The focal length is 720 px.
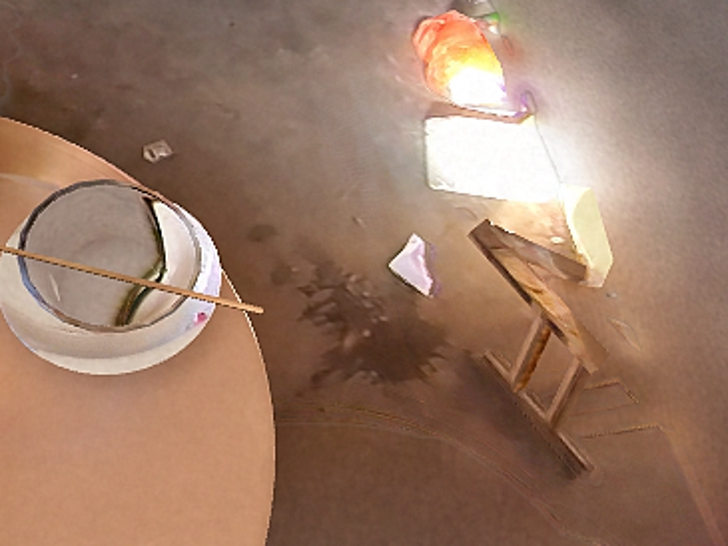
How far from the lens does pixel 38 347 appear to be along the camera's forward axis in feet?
1.925

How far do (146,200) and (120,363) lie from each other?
136mm

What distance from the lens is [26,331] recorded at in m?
0.592

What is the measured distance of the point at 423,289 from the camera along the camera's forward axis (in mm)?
1329

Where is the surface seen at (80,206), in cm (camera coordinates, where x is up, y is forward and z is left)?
(5.6, 61.3, 23.4)

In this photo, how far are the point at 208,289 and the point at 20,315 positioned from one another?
0.144m

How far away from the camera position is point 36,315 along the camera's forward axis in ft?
2.000

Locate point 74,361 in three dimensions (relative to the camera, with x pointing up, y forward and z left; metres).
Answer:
(-0.069, 0.593, 0.228)

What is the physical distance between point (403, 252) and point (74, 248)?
77.4 centimetres

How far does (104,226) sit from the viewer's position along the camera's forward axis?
64.4 centimetres

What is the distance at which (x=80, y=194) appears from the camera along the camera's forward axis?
1.977 ft

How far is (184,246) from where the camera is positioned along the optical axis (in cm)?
62.1

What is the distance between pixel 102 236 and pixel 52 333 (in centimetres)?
9.5

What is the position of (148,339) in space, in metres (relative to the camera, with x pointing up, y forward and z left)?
(-0.055, 0.631, 0.183)

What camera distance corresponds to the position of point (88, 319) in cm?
63.1

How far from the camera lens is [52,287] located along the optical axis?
0.619 meters
